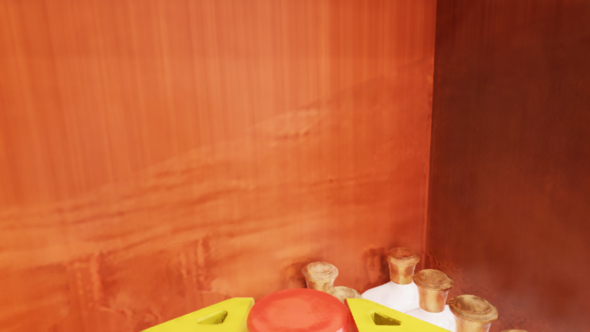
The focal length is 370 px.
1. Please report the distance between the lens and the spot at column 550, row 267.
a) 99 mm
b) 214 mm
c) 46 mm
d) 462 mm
b
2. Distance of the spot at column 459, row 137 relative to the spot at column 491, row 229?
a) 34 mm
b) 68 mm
b
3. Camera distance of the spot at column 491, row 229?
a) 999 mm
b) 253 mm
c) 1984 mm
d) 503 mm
b
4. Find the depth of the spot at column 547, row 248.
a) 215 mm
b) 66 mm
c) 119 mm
a
